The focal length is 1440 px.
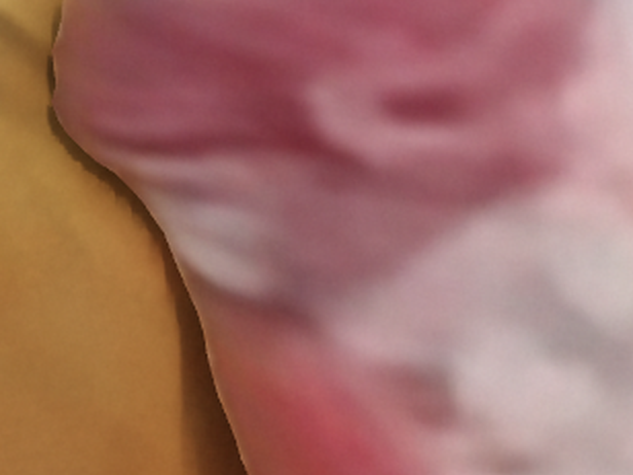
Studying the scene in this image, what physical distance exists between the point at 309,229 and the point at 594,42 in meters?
0.038

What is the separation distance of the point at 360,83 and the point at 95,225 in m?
0.052

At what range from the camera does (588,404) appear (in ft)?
0.469

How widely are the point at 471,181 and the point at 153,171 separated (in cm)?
4.5

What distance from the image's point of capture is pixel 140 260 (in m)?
0.184

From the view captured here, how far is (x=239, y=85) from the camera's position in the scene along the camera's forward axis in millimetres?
155

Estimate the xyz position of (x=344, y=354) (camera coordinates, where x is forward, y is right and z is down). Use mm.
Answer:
(155, 3, 12)

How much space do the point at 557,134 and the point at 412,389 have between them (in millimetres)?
31

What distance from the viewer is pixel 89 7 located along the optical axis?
0.559 feet

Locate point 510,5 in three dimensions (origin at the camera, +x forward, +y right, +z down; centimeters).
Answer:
(14.1, 1.9, -2.3)

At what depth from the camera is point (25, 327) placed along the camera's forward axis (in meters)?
0.187

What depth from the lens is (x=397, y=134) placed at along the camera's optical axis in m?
0.146

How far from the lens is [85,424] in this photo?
18.7 cm

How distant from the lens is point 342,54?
0.478 feet

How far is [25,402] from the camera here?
0.188m

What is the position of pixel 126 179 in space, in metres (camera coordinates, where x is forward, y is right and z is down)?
(0.180, -0.023, -0.007)

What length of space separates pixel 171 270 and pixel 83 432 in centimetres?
2.4
